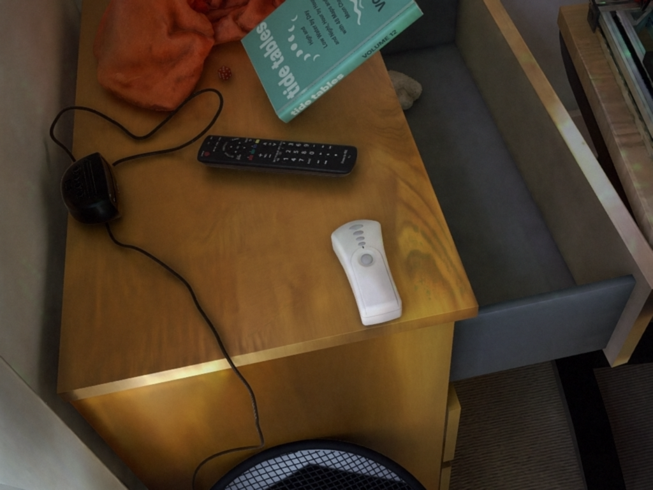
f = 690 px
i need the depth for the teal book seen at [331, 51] 92.9 centimeters.
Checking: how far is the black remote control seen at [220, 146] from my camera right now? 92.8 centimeters.
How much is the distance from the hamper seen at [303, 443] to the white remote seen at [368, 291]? 32.5 centimeters.
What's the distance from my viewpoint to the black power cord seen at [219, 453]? 90.6 centimeters.
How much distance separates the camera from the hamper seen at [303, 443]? 97.5 centimeters.
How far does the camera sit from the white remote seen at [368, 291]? 75.7 centimeters.
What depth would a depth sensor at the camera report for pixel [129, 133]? 99.0 centimeters.
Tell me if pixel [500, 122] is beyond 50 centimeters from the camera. Yes.
